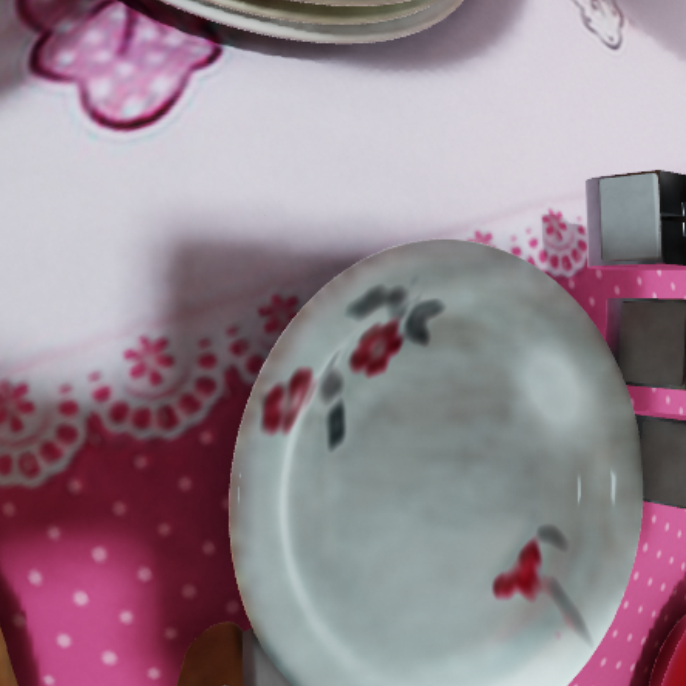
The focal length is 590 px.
Query: What is the distance between the camera and the flowered plate at pixel x=472, y=580? Measure in centimeters. Tell me briefly.
Result: 16cm.
Query: Out of the spot at x=238, y=179 and the spot at x=90, y=677, which one is the farther away? Tell me briefly.
Result: The spot at x=238, y=179, by depth.
Query: Has the spot at x=292, y=232 got more than 28cm of space between it and the camera?
Result: no
Query: If I drew a straight line from the flowered plate at pixel x=472, y=580 to the spot at x=238, y=179, how long would it be? Measure in centimeters. Tell me briefly.
Result: It comes to 13cm.
Query: The spot at x=578, y=98 further away than the spot at x=238, y=340?
Result: yes
Query: I want to know how far the spot at x=397, y=411 is from the spot at x=317, y=121. Measure in centimeters. Tell me briefly.
Result: Somewhere around 9cm.
Query: Find the distance between the spot at x=317, y=121 and the camera. Measure in centimeters. Tell me briefly.
Result: 17cm from the camera.
Query: depth from camera for the spot at x=397, y=411
Measure in centimeters. Tell me briefly.
Result: The depth is 16cm.
